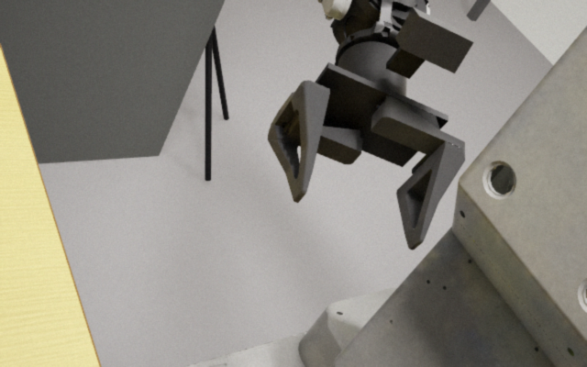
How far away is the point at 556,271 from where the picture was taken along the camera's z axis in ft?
1.775

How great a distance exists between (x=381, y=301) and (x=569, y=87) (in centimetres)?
71.1

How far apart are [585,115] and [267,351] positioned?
766 mm

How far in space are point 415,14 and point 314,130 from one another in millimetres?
102

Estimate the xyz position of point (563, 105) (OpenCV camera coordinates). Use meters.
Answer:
(0.206, -0.059, 0.525)

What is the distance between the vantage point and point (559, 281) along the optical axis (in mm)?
540

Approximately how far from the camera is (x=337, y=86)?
50.6cm

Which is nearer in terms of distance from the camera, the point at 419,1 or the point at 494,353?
the point at 419,1

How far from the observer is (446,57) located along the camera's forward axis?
1.510ft

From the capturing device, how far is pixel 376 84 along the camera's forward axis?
0.505m

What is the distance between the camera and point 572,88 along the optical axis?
1.700 ft

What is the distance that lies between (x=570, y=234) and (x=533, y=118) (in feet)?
0.310

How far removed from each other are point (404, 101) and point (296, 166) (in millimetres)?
96

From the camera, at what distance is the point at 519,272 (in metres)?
0.578

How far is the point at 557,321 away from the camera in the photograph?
1.829ft

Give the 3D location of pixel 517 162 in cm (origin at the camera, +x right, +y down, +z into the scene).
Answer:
(18.2, -1.7, 56.0)

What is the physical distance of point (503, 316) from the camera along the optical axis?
652 mm

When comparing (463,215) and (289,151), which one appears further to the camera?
(463,215)

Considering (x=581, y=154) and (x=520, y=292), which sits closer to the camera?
(x=581, y=154)

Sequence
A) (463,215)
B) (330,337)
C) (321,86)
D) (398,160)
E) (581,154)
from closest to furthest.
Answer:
(321,86), (581,154), (398,160), (463,215), (330,337)

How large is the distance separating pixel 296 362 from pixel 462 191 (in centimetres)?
64.5

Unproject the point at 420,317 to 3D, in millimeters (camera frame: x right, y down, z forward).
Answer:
(135, 143, 733)

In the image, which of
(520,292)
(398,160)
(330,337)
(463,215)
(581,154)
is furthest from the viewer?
(330,337)
